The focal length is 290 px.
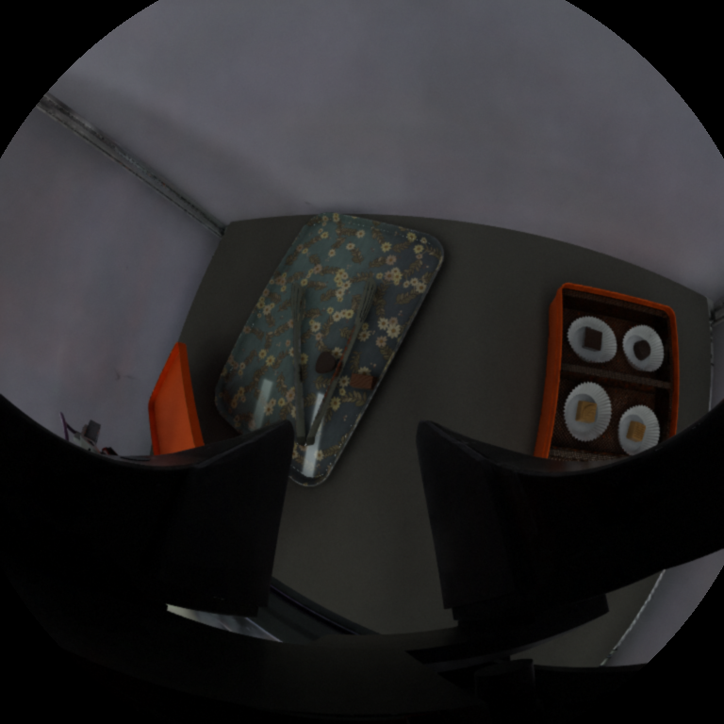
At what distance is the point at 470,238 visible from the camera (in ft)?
1.360

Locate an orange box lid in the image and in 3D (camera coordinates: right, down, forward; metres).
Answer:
(175, 387), at (-0.332, 0.046, 0.435)

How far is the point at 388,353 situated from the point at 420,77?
0.368 meters

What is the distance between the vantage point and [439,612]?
0.989ft

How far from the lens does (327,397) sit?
0.412 metres

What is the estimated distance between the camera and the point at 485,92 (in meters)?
0.186

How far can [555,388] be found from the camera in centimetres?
28.0

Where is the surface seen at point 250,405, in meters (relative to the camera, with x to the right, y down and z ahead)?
(-0.201, 0.079, 0.484)

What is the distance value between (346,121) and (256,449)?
40.5 centimetres

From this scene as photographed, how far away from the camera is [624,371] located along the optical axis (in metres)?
0.288

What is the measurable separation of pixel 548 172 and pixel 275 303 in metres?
0.495

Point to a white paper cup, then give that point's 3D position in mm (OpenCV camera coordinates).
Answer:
(656,341), at (420, -29, 252)

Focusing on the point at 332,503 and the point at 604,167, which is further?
the point at 332,503

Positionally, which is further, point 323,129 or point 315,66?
point 323,129

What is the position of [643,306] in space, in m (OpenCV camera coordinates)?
(0.389, -0.076, 0.254)

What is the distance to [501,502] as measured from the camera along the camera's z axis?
48 millimetres

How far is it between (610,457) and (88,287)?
968 mm

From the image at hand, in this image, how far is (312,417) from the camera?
1.429 feet

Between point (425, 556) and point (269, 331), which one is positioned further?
point (269, 331)
